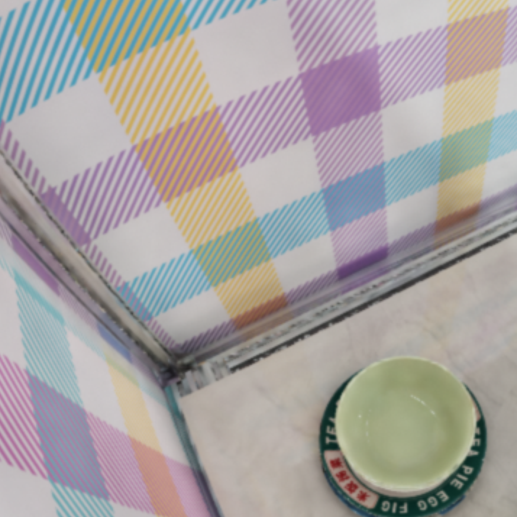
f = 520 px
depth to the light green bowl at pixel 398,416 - 24.1 inches.
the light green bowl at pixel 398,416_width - 6.2 inches.
